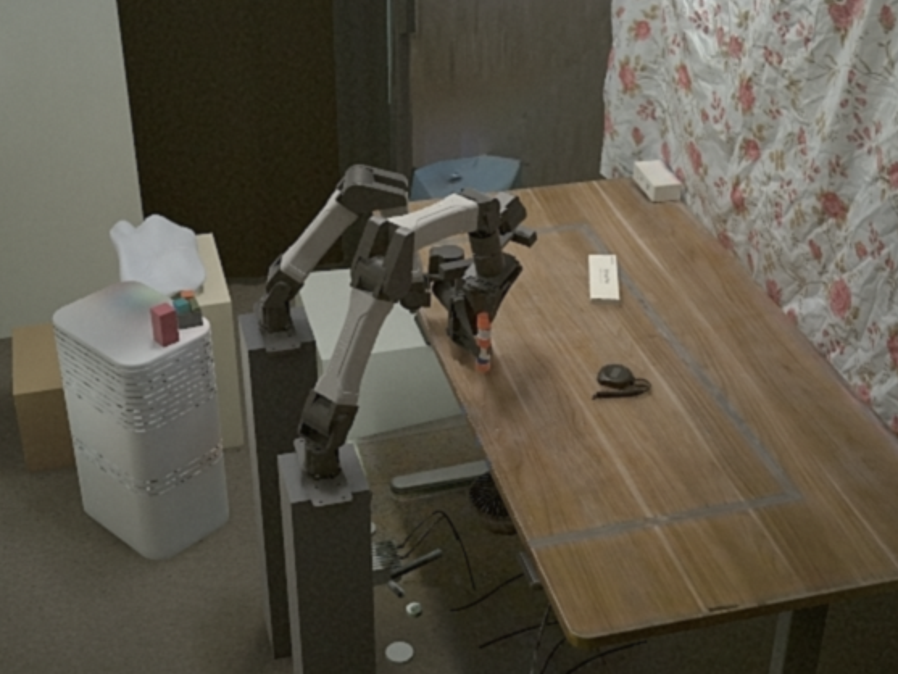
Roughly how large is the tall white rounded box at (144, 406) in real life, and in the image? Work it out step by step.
Real span ≈ 71.5 cm
Edges: (124, 281), (170, 557)
Span in pixels = √((170 - 124)² + (557 - 281)²) = 280 px
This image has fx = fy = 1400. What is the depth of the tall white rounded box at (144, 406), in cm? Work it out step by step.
Depth = focal length × real span / span in pixels = 1400 × 71.5 / 280 = 357.5 cm
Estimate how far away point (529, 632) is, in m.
3.338
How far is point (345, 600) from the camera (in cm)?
255.3
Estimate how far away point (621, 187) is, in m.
3.436
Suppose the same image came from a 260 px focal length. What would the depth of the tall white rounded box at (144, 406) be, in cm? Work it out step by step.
Depth = focal length × real span / span in pixels = 260 × 71.5 / 280 = 66.4 cm
